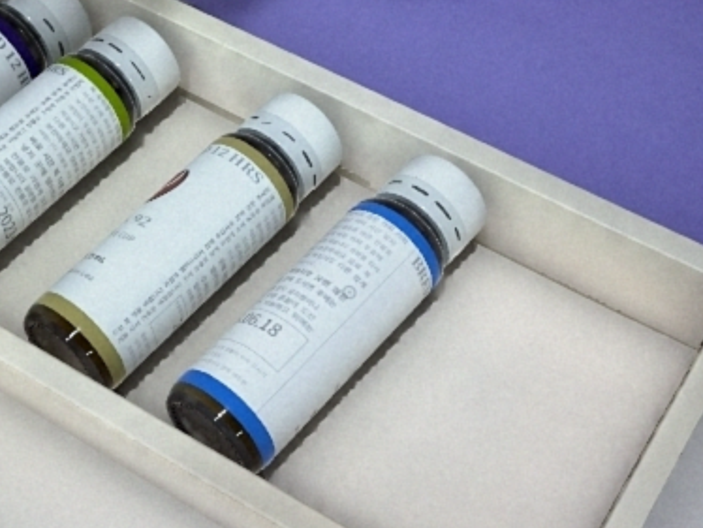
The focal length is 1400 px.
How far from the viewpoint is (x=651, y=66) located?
1.128ft

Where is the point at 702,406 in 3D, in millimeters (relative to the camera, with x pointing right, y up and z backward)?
(63, -26, -259)

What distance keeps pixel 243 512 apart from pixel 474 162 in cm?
8.9

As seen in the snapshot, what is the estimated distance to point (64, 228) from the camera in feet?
1.03

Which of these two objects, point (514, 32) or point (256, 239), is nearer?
point (256, 239)

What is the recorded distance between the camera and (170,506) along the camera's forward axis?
0.901 ft

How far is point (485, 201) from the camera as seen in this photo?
30.0 cm

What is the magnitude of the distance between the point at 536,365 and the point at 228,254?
2.68 inches

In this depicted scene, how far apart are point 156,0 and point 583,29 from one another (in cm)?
10.7

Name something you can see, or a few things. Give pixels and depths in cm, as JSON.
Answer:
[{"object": "white bottle", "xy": [279, 378], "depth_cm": 26.5}]

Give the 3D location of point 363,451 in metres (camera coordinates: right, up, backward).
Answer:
(0.002, -0.038, -0.282)

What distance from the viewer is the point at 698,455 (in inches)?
11.29

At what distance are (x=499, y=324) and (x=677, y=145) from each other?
67 millimetres

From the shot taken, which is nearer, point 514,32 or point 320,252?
point 320,252

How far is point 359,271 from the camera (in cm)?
27.7

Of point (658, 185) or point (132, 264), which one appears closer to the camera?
point (132, 264)

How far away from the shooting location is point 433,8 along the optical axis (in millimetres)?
354

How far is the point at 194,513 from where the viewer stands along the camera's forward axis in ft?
0.90
